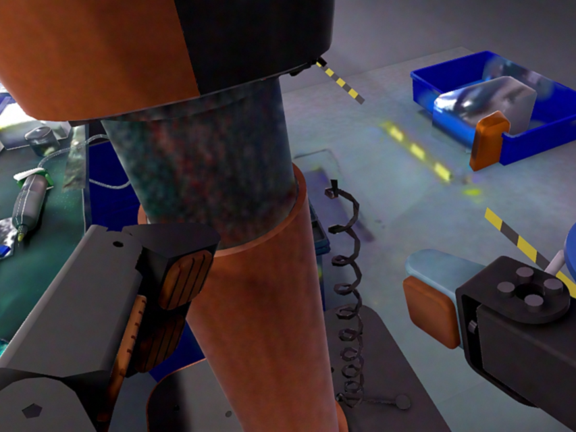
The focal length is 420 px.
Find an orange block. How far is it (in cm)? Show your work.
Position in the image: (483, 136)
Edges: (482, 168), (497, 110)
Apparent size = √((497 - 482)² + (168 - 110)²) = 60 px
Actual size ≈ 23.9 cm
Depth = focal length · actual size / apparent size = 420 · 23.9 / 60 = 167.3 cm
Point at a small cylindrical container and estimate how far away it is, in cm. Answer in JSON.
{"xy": [38, 139], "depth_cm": 67.8}
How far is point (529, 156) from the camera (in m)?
1.806
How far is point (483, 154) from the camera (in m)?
1.716
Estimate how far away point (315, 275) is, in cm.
45.0
